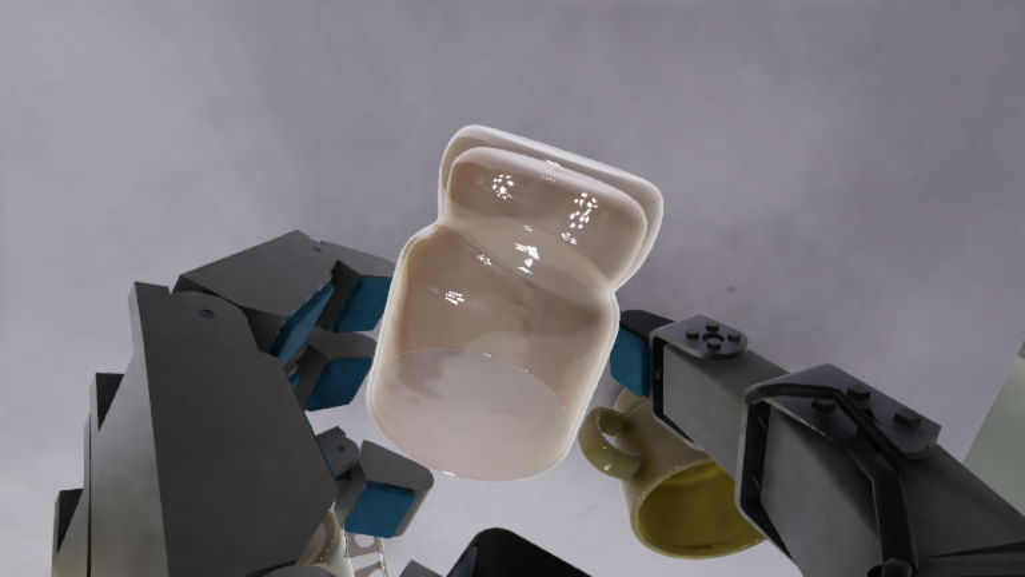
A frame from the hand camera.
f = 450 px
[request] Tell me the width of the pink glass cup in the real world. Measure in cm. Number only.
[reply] 6.9
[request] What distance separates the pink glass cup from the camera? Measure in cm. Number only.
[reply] 12.4
